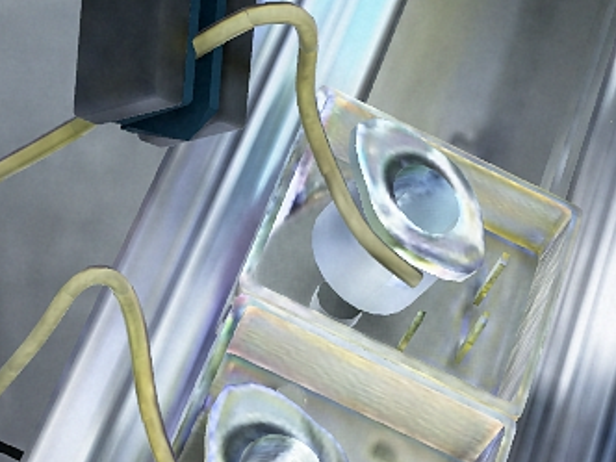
Query: What's the depth to pixel <373, 436>? Round it.
Result: Close to 0.39 m.
Query: hey which is further back, pixel <192, 414> or pixel <572, 314>
Result: The more distant is pixel <572, 314>.
Query: How far does the camera sit from pixel <399, 327>? Round it.
Result: Around 0.41 m.
Query: I'd like the distance from the camera to pixel <537, 373>. Round it.
Result: Maybe 0.41 m.
Query: What distance separates pixel <468, 264> from the camera? Round it.
Result: I'd say 0.37 m.
Query: what is distance of pixel <206, 255> to the camera
Round it.
Result: I'd estimate 0.40 m.
Query: distance pixel <373, 436> and pixel <192, 414>
Round it.
Result: About 0.04 m.
